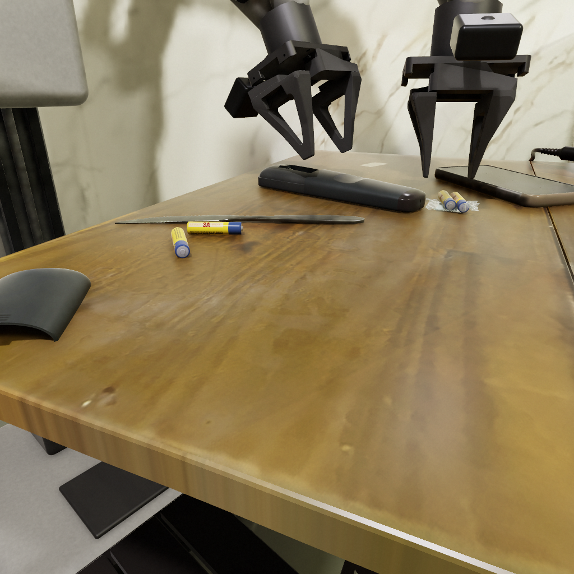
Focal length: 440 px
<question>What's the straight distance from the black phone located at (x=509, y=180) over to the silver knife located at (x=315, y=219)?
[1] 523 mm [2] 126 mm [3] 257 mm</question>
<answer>[3]</answer>
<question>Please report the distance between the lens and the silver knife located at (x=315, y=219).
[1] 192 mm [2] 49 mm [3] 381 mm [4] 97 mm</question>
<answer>[3]</answer>
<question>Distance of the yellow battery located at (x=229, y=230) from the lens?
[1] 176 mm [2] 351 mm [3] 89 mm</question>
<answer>[2]</answer>
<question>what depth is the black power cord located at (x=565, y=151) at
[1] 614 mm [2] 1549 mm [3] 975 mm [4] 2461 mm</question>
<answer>[1]</answer>
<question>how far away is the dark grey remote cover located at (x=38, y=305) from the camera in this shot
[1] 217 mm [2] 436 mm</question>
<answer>[1]</answer>
